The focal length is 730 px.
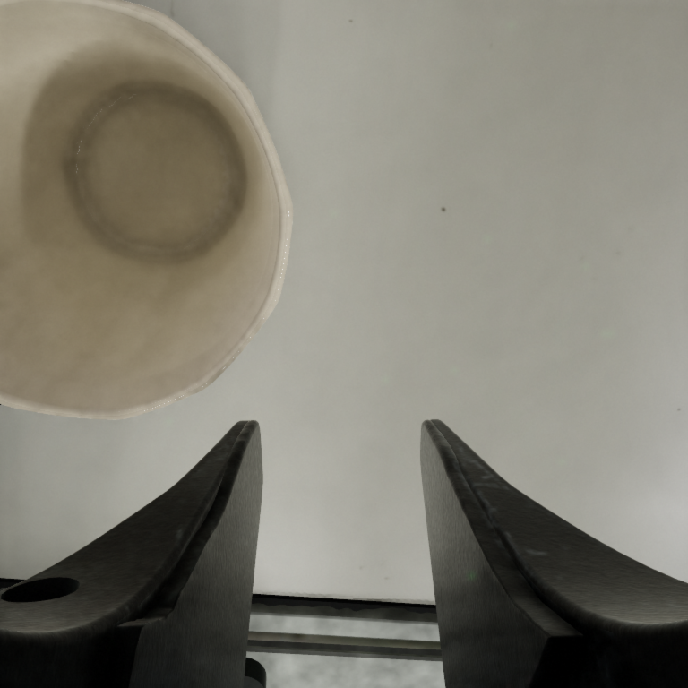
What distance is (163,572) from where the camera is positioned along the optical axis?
0.260 ft

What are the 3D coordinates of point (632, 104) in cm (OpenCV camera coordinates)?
(10.1, -8.3, 25.5)

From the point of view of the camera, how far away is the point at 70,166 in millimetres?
235

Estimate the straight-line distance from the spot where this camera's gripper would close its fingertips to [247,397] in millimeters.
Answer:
138

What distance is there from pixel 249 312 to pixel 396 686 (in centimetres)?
23.2

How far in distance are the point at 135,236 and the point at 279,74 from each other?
0.072 m

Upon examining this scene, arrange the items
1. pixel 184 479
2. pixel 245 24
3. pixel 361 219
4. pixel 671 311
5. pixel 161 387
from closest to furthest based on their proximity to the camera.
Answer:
pixel 184 479 < pixel 161 387 < pixel 245 24 < pixel 361 219 < pixel 671 311

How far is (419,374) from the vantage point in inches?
10.99

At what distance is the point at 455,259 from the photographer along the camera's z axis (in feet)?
0.874

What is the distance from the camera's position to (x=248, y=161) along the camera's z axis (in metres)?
0.232

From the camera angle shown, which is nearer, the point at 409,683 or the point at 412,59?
the point at 412,59

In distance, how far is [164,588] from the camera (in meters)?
0.079

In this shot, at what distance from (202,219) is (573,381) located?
153mm

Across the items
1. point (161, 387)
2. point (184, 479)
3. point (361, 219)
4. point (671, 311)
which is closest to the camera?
point (184, 479)

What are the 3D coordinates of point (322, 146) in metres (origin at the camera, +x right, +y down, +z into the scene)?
(-0.007, -0.067, 0.250)

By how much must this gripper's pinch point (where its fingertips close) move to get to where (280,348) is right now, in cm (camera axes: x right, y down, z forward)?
(-2.3, -1.2, 12.8)

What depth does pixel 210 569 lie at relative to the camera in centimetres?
9.4

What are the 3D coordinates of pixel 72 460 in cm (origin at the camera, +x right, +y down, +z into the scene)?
(-10.3, 4.4, 27.7)

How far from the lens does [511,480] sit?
0.297 metres

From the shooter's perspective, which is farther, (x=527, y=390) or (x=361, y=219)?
(x=527, y=390)

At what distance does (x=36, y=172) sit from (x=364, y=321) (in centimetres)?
12.0

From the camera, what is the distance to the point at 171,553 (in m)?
0.084

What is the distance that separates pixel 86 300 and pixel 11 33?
0.265 feet

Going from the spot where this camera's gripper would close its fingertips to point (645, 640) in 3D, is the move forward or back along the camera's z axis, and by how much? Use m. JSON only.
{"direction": "back", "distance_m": 0.095}

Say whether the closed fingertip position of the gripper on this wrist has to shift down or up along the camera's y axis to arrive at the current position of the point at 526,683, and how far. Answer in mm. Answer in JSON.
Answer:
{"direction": "down", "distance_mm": 18}

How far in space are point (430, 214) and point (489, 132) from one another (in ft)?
0.113

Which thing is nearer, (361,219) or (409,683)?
(361,219)
